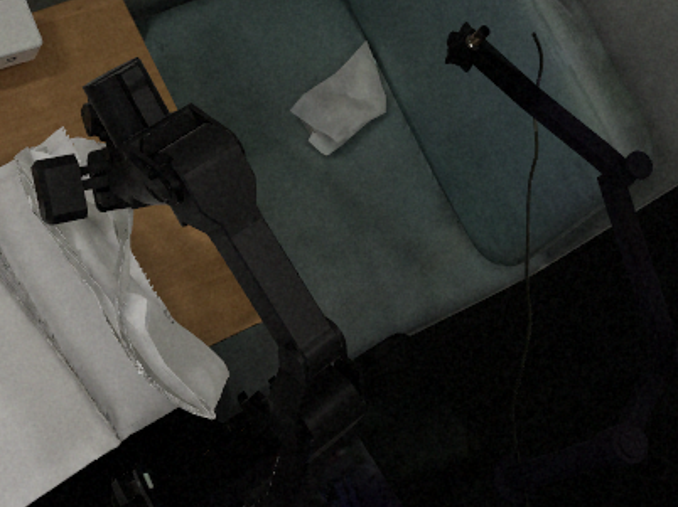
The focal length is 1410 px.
**Question:** Tell me how wide the white napkin is. Use m. A rough figure will do. Leave out the unit.
**Answer:** 0.1

